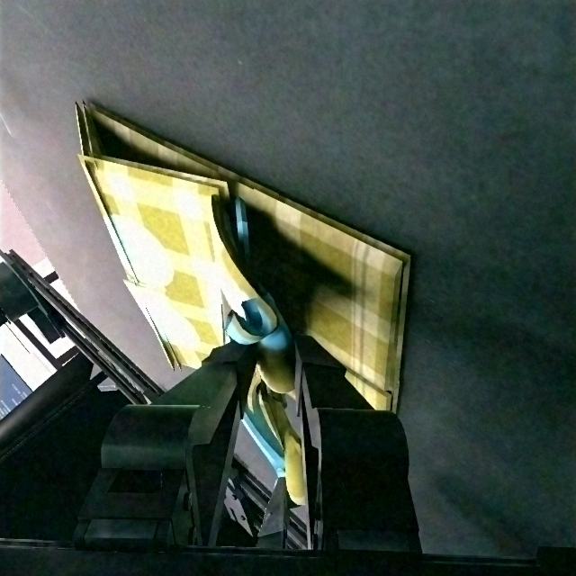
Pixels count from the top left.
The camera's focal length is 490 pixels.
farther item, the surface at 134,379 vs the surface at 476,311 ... the surface at 134,379
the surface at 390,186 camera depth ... 16.4 centimetres
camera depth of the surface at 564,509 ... 20.5 centimetres
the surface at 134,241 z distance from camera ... 26.1 centimetres
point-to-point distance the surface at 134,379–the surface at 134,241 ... 53.0 centimetres
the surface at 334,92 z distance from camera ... 15.6 centimetres
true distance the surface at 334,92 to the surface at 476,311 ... 8.9 centimetres
